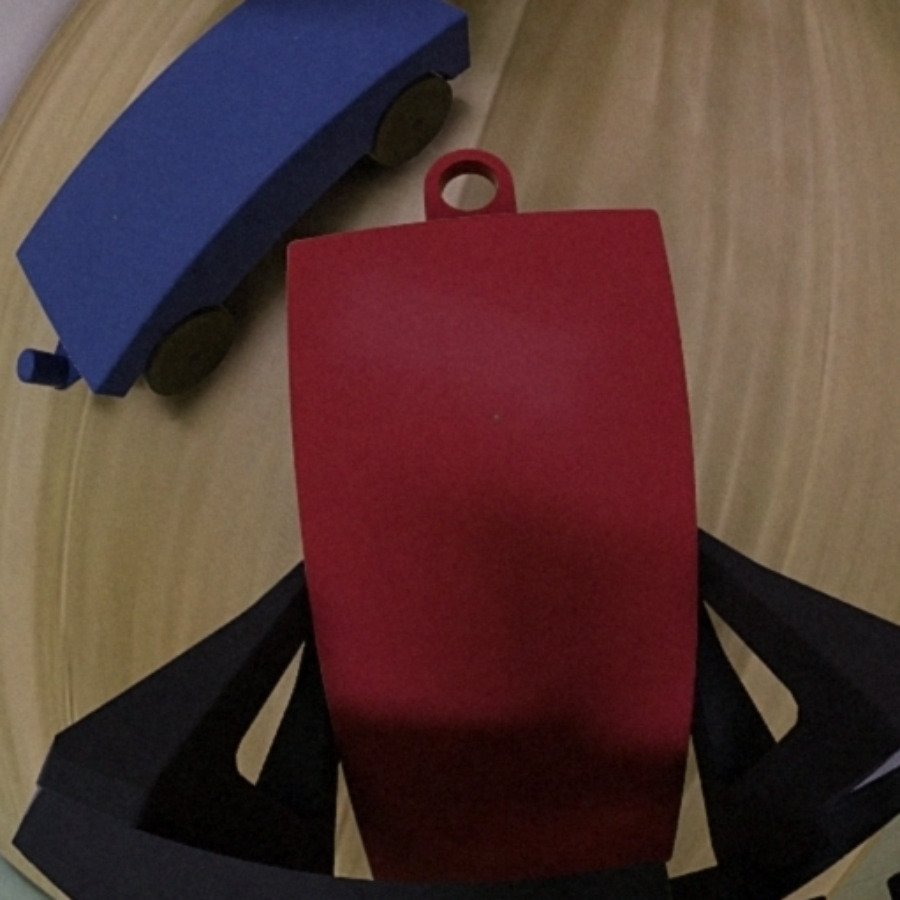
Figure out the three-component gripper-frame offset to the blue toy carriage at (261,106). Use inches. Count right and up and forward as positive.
-2.5, 3.9, 2.3
